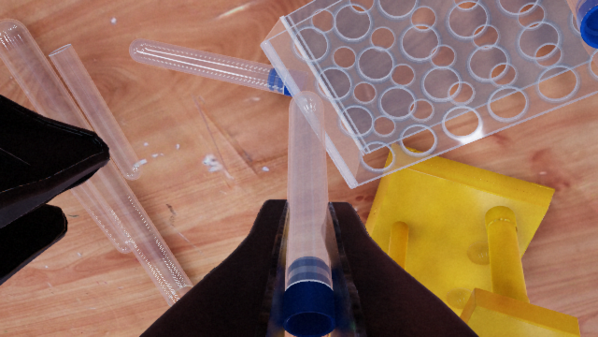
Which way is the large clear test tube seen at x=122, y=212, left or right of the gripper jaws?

left

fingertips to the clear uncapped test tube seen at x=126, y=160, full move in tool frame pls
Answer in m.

left: 0.093 m / down: 0.019 m / forward: 0.149 m

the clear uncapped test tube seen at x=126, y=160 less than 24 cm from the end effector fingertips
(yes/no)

yes

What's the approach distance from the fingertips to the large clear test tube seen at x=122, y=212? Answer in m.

0.151 m

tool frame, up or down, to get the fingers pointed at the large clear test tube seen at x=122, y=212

down

